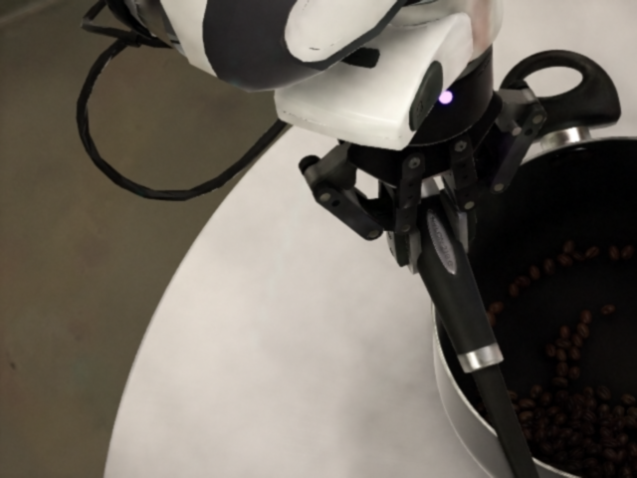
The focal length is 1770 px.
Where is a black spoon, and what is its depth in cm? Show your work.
Pixel: (464, 314)
Endpoints: (450, 340), (490, 326)
Apparent span = √((490 − 450)² + (340 − 326)²) = 42 px
Real span ≈ 2.3 cm
Depth = focal length × real span ÷ apparent span = 1770 × 2.3 ÷ 42 = 96.9 cm
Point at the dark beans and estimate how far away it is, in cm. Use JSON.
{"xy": [592, 448], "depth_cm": 113.9}
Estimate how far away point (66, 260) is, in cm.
210.8
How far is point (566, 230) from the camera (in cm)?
121.8
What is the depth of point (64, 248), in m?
2.116
